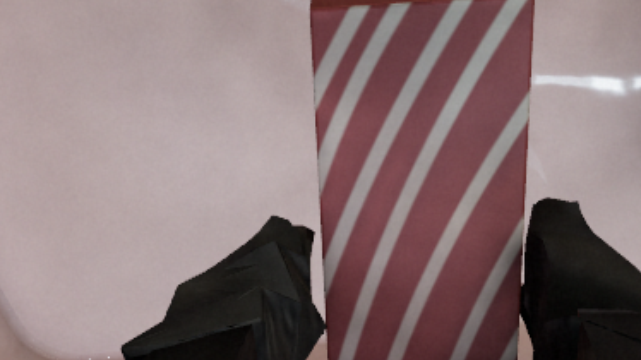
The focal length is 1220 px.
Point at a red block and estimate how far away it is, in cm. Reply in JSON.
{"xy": [443, 206], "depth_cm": 14.5}
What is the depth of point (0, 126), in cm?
22.5
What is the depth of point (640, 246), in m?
0.236
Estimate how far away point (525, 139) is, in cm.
14.1
